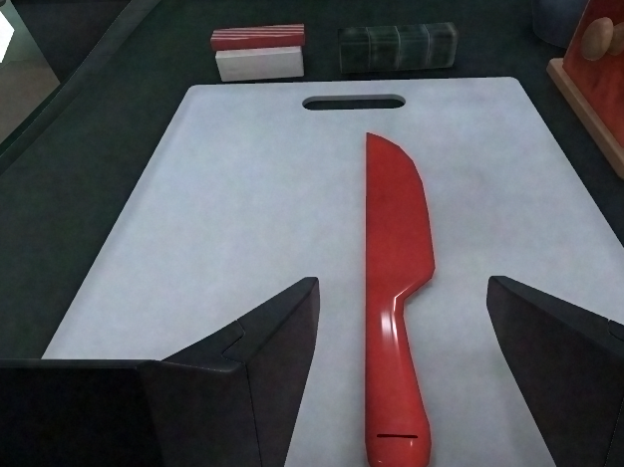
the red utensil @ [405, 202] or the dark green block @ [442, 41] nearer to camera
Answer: The red utensil
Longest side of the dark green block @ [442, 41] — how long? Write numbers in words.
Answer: One hundred two millimetres
